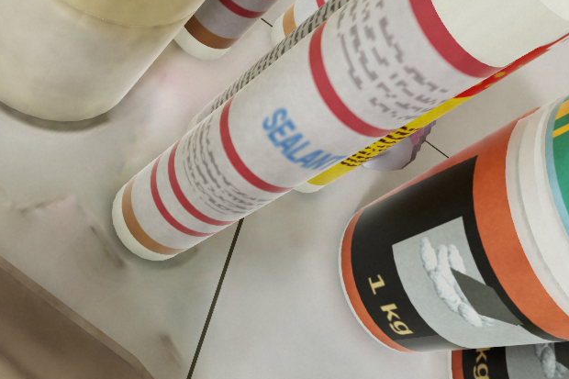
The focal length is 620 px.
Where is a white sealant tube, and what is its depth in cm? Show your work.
Pixel: (315, 83)
Endpoints: (314, 29), (378, 140)
Size in the image = √((378 - 314)² + (140 - 29)²) = 128 px
Actual size ≈ 3.8 cm
Distance = focal length · actual size / size in the image = 620 · 3.8 / 128 = 18.4 cm
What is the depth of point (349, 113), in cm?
18.0
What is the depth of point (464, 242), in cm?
28.8
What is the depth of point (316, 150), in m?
0.199
